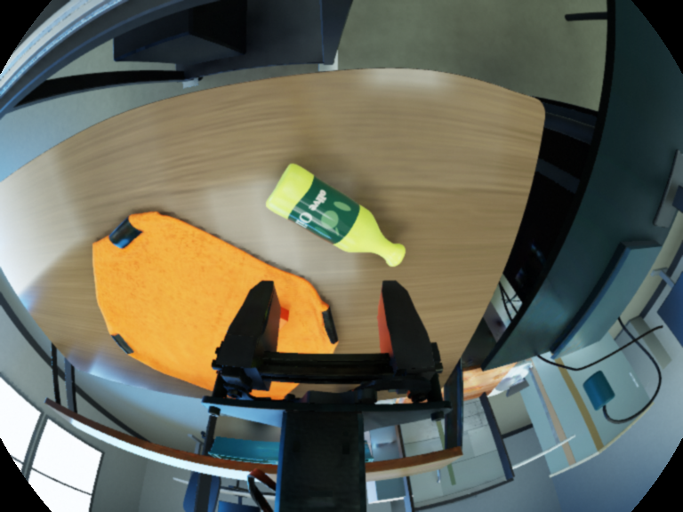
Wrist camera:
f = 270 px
Q1. I need to know which of the laptop at 586,323 and pixel 188,356 is farther from the camera.
A1. the laptop at 586,323

Q2. Pixel 275,158 is it farther from camera than pixel 446,374? Answer yes or no.
A2. no

Q3. What distance separates pixel 372,305 from the camera? Report lengths in inches.
A3. about 10.0 inches

Q4. Give the depth of pixel 94,173 relative to the camera. Report lengths in inches.
A4. about 6.0 inches

Q5. How far away does pixel 404,70 sit from the point where this was shot? Report lengths in inches.
A5. about 5.4 inches

